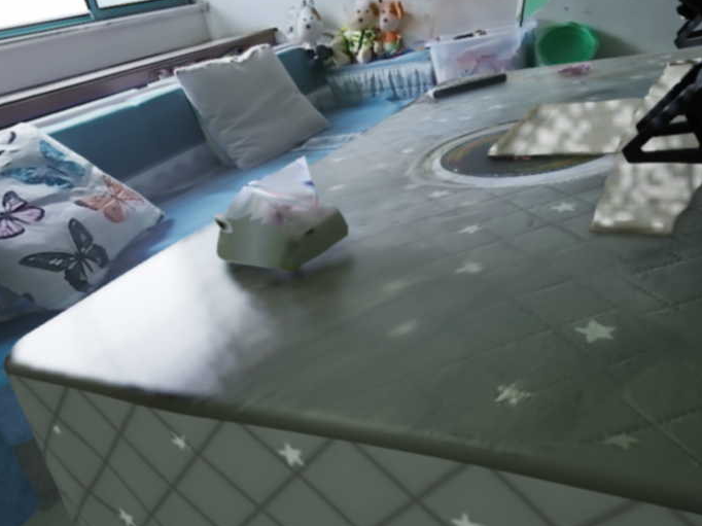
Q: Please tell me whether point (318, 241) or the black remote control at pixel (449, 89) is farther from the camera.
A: The black remote control at pixel (449, 89).
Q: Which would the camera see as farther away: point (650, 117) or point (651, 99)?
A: Point (651, 99).
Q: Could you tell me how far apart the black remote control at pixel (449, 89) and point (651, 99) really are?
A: Approx. 42.7 cm.
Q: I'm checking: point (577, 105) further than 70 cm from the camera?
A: Yep.
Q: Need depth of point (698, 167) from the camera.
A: Approx. 62.0 cm.
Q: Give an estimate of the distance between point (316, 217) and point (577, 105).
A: Approx. 53.8 cm.
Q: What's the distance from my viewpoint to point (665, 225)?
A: Approx. 52.1 cm.
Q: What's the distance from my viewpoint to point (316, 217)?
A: Approx. 60.9 cm.
